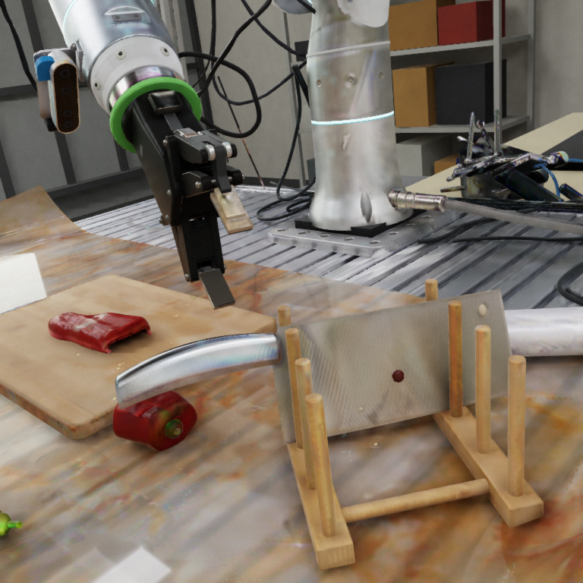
The depth of the surface at (256, 516) is 40.7 cm.
distance from the red pepper at (93, 326) to the surface at (444, 449) is roughly 37.9 cm
In this photo, of the wooden rack at (321, 524) and the red pepper at (93, 326), the one closer to the camera is the wooden rack.
The distance from the camera to the surface at (444, 449) is 44.8 cm.
The camera sees the surface at (186, 208) at a depth of 53.7 cm.
The surface at (302, 554) sits 37.1 cm from the camera.
